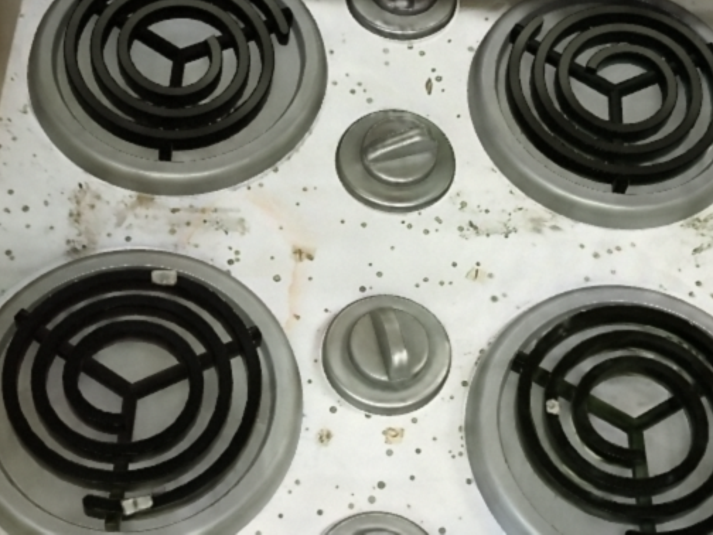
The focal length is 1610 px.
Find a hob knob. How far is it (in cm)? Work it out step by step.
Location: (374, 340)
Opposite edges: (351, 328), (425, 365)
Size in pixels = √((425 − 351)² + (365 − 328)²) = 83 px
Physical size ≈ 3.4 cm
Depth = focal length × physical size / size in pixels = 1610 × 3.4 / 83 = 66.0 cm
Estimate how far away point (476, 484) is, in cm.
64.1
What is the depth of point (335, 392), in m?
0.656
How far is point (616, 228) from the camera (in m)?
0.719
